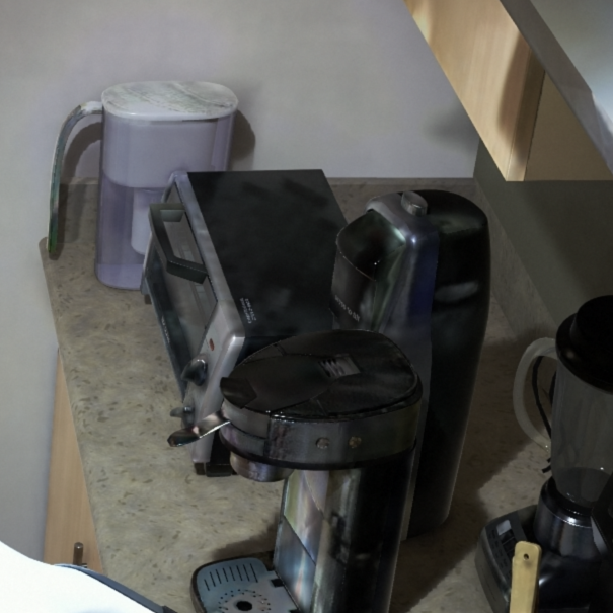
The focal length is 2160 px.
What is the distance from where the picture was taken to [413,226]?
2.274 m

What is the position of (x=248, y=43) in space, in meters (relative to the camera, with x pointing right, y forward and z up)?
(-0.077, 2.875, 0.352)

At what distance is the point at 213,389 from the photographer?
8.071 feet

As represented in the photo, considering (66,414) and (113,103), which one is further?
(66,414)

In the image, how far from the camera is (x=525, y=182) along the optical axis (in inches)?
112.00

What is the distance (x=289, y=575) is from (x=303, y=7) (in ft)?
2.820

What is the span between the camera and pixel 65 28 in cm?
281.0

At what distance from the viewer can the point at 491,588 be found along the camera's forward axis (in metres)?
2.382

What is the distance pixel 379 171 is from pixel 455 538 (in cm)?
70.0

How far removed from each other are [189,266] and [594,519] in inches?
23.58

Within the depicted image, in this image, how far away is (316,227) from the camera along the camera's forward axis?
265.4 cm

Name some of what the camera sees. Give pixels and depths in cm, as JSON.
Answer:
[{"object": "pitcher lid", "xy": [134, 104], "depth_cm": 274.4}, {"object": "coffee maker", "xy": [319, 405], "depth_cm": 215.1}]

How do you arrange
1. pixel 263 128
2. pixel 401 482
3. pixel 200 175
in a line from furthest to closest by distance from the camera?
1. pixel 263 128
2. pixel 200 175
3. pixel 401 482

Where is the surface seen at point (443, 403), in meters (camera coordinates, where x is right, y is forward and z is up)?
(0.152, 2.401, -0.108)

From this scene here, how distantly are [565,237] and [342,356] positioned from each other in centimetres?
57.2

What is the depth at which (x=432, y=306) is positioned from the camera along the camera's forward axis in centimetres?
231.4

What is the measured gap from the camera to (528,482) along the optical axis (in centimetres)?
261.2

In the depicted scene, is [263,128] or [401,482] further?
[263,128]
